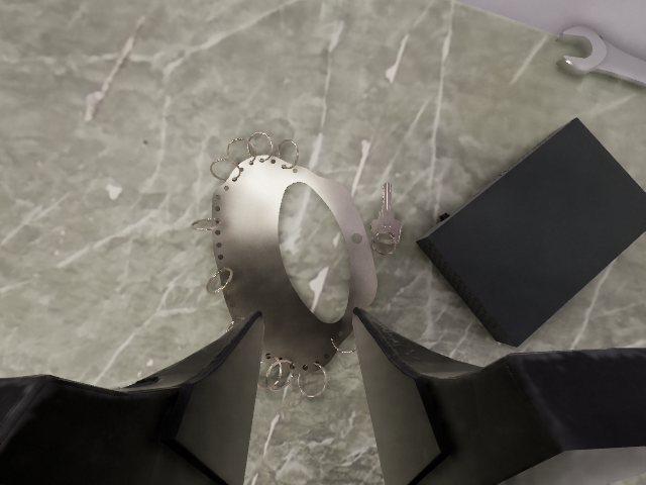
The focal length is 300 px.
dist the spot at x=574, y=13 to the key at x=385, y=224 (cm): 25.7
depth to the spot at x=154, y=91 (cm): 25.0
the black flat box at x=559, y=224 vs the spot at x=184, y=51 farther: spot at x=184, y=51
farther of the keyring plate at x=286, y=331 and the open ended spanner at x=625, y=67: open ended spanner
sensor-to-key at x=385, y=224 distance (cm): 23.9
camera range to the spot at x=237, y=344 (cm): 10.2
